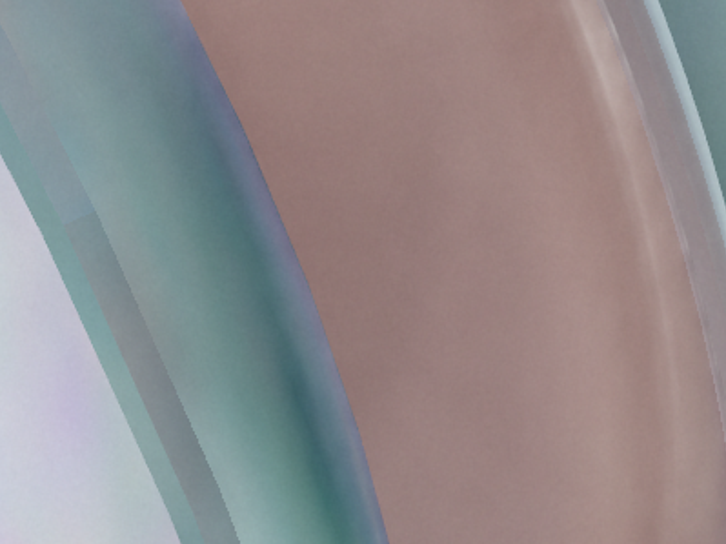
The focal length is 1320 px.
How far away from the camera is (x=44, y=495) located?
0.132 m

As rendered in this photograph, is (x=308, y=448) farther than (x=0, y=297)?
No

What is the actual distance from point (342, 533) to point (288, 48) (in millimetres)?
82

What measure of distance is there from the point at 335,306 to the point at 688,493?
4.9cm

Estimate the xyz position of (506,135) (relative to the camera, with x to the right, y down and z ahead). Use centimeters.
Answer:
(1.4, -1.3, 12.5)

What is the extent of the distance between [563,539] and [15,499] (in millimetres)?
57

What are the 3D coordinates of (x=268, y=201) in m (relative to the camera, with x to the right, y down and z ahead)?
(-0.006, -0.004, 0.079)

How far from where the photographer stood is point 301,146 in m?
0.145

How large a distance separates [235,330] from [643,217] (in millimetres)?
61

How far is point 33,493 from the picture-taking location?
134 mm

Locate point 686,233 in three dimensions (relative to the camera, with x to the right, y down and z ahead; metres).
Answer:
(0.020, -0.002, 0.081)

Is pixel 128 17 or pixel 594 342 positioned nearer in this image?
pixel 128 17

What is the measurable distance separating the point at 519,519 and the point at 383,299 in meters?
0.029

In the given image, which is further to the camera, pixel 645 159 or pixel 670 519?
pixel 670 519

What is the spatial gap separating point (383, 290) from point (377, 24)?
0.030 meters

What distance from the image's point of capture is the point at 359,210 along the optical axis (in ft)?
0.470

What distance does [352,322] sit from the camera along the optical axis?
0.151m

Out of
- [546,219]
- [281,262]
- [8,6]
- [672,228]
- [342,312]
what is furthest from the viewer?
[342,312]

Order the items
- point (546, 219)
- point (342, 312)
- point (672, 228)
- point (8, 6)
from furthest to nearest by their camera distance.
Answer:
point (342, 312), point (546, 219), point (672, 228), point (8, 6)

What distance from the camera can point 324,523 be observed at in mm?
66

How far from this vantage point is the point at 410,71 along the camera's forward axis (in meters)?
0.131

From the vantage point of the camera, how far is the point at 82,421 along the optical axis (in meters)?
0.121

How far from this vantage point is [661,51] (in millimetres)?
80
